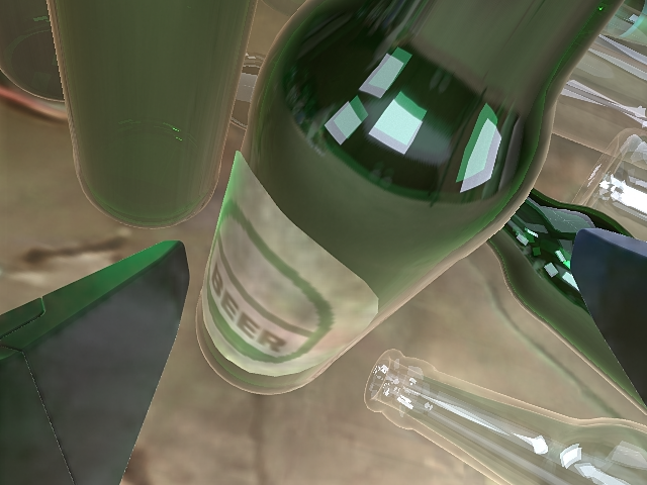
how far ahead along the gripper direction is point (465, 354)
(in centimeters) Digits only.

10.8

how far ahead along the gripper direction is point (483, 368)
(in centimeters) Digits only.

10.4

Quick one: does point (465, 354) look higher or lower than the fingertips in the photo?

lower

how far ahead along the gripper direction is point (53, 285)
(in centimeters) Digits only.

8.1

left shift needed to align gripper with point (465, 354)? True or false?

false

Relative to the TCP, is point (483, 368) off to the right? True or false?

true

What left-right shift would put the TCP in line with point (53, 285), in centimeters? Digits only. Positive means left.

+12.9

